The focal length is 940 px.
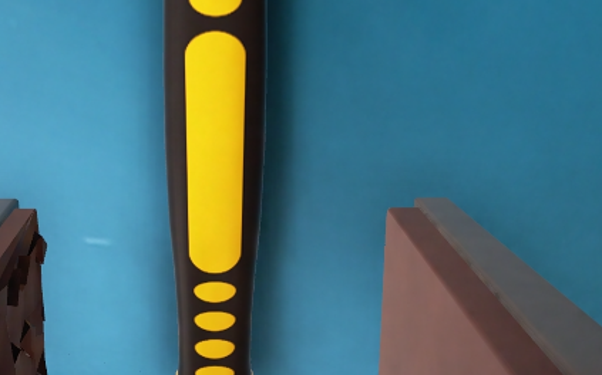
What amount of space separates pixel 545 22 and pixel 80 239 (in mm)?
62

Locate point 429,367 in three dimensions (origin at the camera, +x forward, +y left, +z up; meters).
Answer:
(0.077, -0.010, -0.015)

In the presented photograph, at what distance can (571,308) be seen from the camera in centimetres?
6.5

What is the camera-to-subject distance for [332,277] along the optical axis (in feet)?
0.414

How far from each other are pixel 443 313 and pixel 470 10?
0.147ft

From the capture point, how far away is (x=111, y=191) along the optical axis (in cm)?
11.5

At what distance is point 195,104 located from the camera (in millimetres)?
99

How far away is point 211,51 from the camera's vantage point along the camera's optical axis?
9.6cm

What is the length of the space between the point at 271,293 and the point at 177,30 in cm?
4.5

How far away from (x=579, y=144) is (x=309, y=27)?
0.037 m

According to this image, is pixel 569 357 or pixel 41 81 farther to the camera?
pixel 41 81

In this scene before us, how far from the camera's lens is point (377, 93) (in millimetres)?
110

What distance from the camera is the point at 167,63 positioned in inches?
3.87

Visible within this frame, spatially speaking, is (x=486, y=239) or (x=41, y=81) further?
(x=41, y=81)

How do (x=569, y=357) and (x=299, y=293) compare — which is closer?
(x=569, y=357)

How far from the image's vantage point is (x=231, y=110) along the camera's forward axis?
100 mm

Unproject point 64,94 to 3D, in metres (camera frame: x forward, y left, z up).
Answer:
(0.107, 0.027, 0.011)
